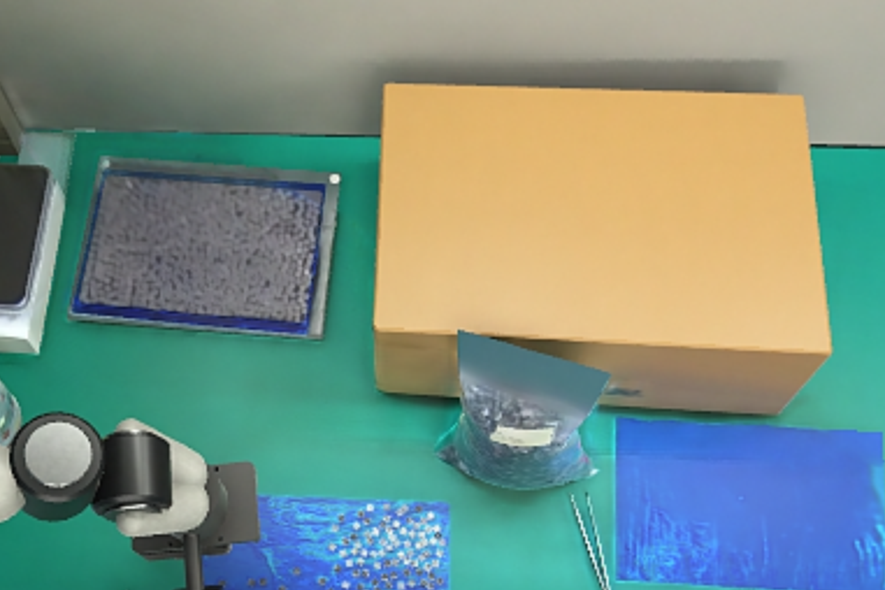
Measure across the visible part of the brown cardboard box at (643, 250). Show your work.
Actual span ≈ 37.2 cm
Edge pixels: (376, 243), (822, 255)
Span in the image = √((822 − 376)² + (255 − 243)²) = 446 px
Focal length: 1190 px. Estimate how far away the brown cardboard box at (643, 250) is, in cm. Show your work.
Distance from the camera = focal length × actual span ÷ span in the image = 1190 × 37.2 ÷ 446 = 99.3 cm
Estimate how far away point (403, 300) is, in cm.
100.2
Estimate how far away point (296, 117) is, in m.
1.226
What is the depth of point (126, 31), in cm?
111.2
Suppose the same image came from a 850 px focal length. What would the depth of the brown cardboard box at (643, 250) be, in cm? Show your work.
Distance from the camera = focal length × actual span ÷ span in the image = 850 × 37.2 ÷ 446 = 70.9 cm
